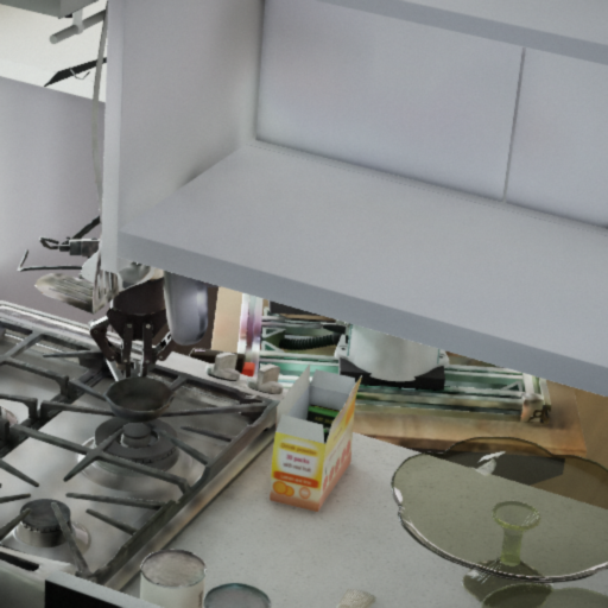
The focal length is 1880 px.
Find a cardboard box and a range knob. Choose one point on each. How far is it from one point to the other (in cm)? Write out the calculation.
Cardboard box: pixel (298, 476), depth ≈ 244.8 cm
Range knob: pixel (268, 377), depth ≈ 270.5 cm
Difference in the image plane ≈ 12.8 cm
Depth difference = 270.5 − 244.8 = 25.7 cm
Total distance = √(difference in the image plane² + depth difference²) = √(12.8² + 25.7²) = 28.7 cm
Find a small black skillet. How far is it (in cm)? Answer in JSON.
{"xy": [149, 392], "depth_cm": 259.5}
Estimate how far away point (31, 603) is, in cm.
217.5
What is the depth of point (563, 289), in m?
1.85
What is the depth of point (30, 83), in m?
3.90
